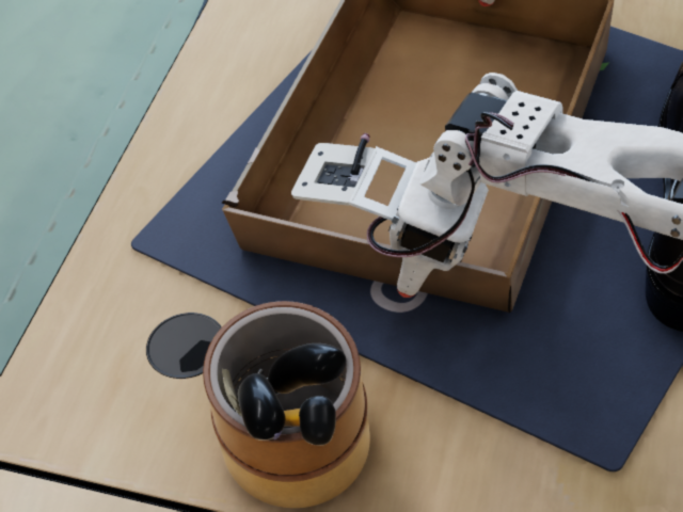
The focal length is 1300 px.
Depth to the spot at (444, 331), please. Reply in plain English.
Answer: Somewhere near 88.4 cm.
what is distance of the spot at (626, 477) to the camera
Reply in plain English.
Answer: Close to 80.6 cm.
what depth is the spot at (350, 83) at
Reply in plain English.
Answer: Estimated at 103.4 cm.
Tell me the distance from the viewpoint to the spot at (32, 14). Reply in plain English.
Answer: Depth: 230.2 cm.
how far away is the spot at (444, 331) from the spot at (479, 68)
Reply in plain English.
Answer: Around 25.9 cm.
